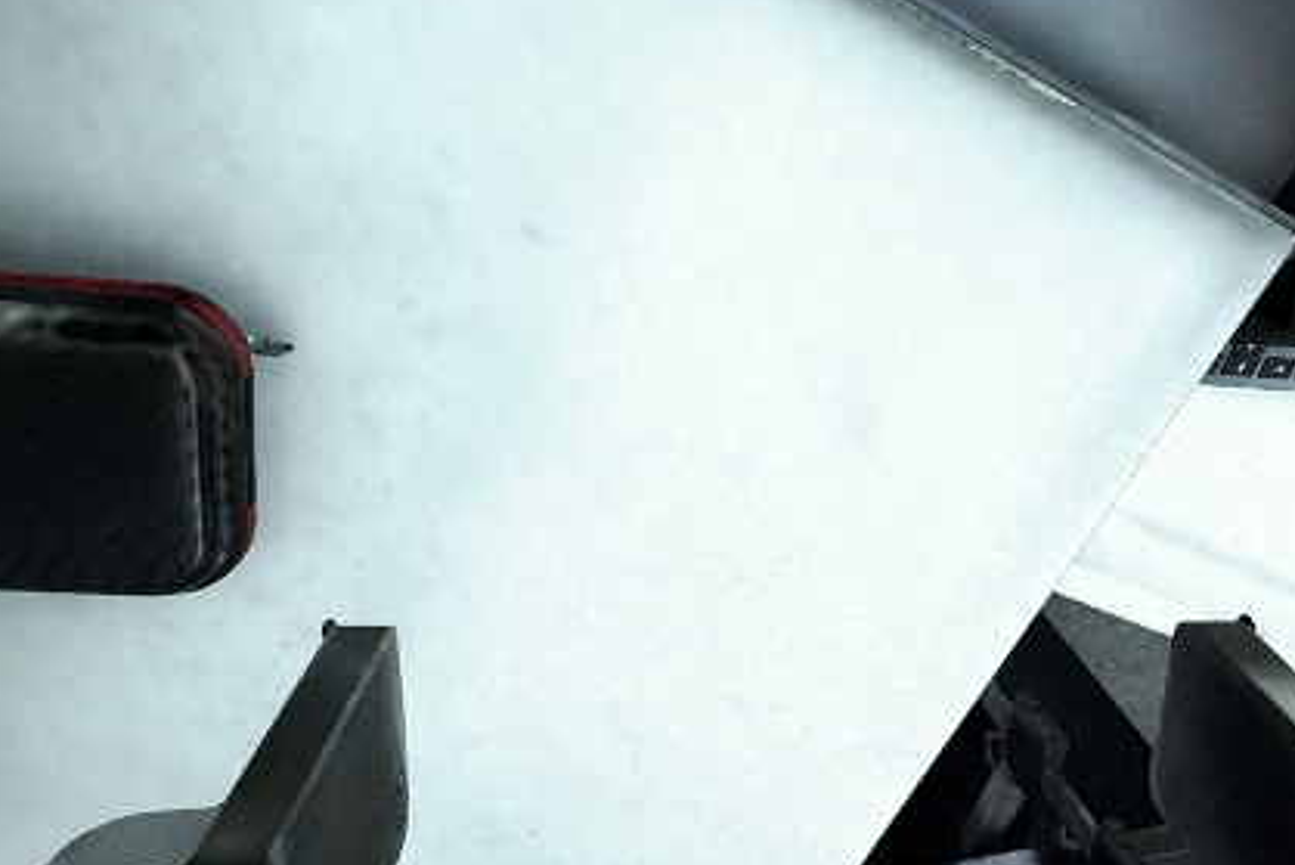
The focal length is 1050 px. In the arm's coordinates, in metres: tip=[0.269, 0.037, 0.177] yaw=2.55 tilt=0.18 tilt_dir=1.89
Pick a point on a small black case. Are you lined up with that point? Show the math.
Small black case: pixel (72, 497)
Spot straight below the gripper: (641, 297)
Error right in the image ≈ -0.123 m
Error up in the image ≈ -0.028 m
Image right, in the arm's axes = (cos(yaw), sin(yaw)) = (cos(2.55), sin(2.55)) = (-0.830, 0.558)
Image up, in the arm's axes = (-sin(yaw), cos(yaw)) = (-0.558, -0.830)
Move = error right × image right + error up × image up = -0.123 × (-0.830, 0.558) + (-0.028) × (-0.558, -0.830) = (0.118, -0.045) m
New position = tip + move = (0.269, 0.037) + (0.118, -0.045) = (0.387, -0.008) m
Distance to move = √(0.118² + (-0.045)²) = 0.126 m
Lined up (within 0.02 m)? 0.126 ≥ 0.02, so no
